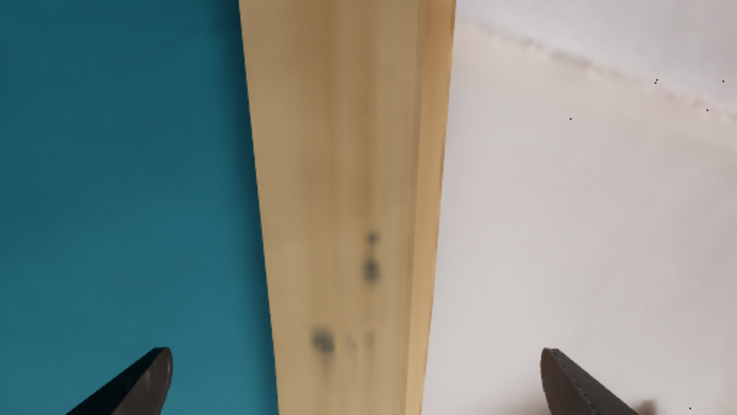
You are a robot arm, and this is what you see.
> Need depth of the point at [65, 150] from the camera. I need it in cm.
14.1
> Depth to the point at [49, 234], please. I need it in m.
0.151
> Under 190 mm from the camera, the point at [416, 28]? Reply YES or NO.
YES.
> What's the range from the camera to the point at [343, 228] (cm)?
12.8
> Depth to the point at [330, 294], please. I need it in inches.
5.4
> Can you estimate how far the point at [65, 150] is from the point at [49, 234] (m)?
0.024
